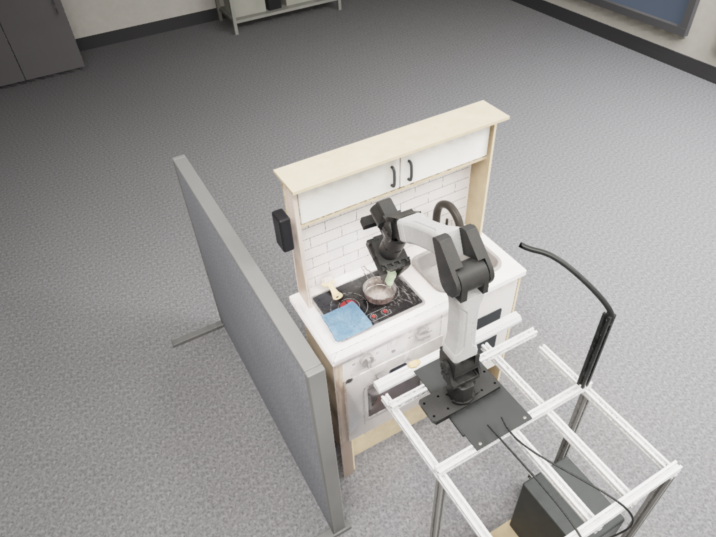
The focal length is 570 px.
> Find the distance between the silver metal pan near (377, 294) and the blue folded cloth near (341, 319).
(1) 0.69 m
(2) 0.41 m
(3) 0.24 m
(4) 0.14 m
(4) 0.14 m
> Find the distance between the spot at pixel (601, 483) and the spot at pixel (575, 250).
(1) 3.73 m
(2) 1.17 m
(3) 2.54 m
(4) 1.72 m
(2) 1.17 m
> Find the distance between the spot at pixel (432, 195) and the spot at pixel (266, 184).
(1) 2.80 m
(2) 4.63 m
(3) 1.69 m
(4) 1.02 m
(3) 1.69 m
> Find the distance between the spot at pixel (569, 314) and the spot at pixel (349, 342).
(1) 1.28 m
(2) 2.52 m
(3) 4.98 m
(1) 1.28 m
> Is the blue folded cloth near (341, 319) nearer than 0.72 m to the camera or not?
(1) No
(2) Yes
(1) No
> How far is the spot at pixel (266, 184) from where the picture was taken?
(1) 6.68 m
(2) 3.22 m
(3) 1.55 m
(2) 3.22 m
